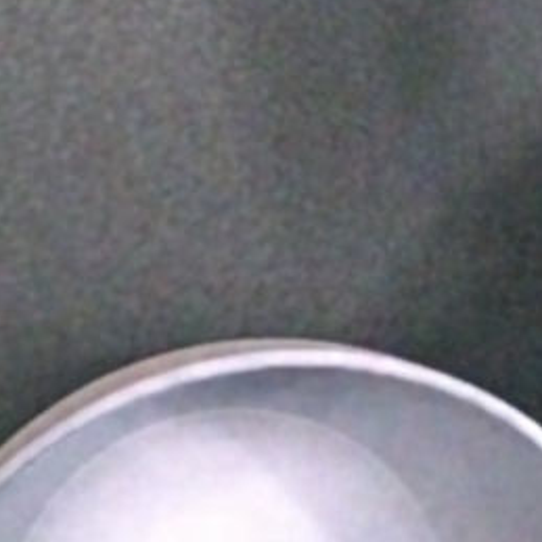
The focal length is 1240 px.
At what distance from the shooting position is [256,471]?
0.722ft

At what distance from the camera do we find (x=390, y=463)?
225 mm

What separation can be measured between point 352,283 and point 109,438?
51mm

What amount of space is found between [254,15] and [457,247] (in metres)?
0.056

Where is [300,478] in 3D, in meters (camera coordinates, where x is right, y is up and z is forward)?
(0.005, -0.037, 0.222)

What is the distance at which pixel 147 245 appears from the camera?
21.6 cm

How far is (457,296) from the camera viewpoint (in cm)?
22.9

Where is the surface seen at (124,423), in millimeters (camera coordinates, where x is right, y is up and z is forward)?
(-25, -26, 213)

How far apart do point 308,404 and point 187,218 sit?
39 mm

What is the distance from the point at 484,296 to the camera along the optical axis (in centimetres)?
23.0

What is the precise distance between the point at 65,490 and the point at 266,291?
1.94 inches

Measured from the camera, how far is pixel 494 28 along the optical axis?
22.6 centimetres

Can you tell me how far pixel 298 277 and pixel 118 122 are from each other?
0.139 feet

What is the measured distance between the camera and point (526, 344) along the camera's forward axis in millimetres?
233

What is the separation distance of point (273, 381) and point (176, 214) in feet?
0.110

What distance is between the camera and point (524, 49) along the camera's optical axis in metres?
0.227

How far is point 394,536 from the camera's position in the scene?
8.92 inches

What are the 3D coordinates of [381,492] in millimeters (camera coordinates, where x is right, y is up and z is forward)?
(20, -40, 225)
